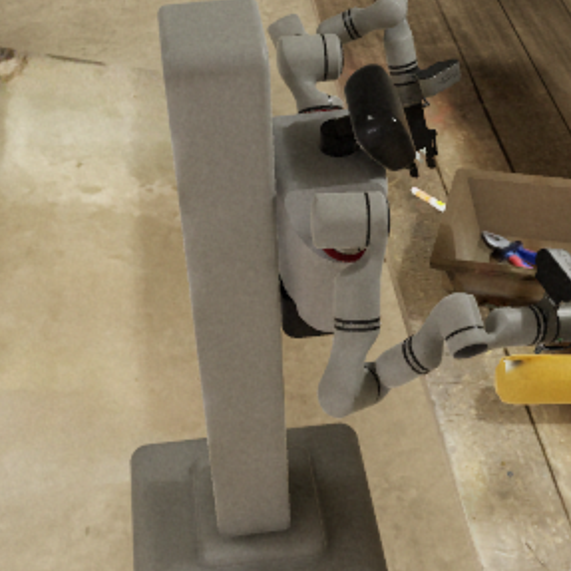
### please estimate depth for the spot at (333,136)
1.79 meters

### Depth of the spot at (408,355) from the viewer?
1.58 meters

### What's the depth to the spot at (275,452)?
2.17 meters

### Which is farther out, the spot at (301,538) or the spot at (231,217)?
The spot at (301,538)

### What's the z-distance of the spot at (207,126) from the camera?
1.66 meters

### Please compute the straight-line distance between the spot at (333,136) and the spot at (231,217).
0.21 meters

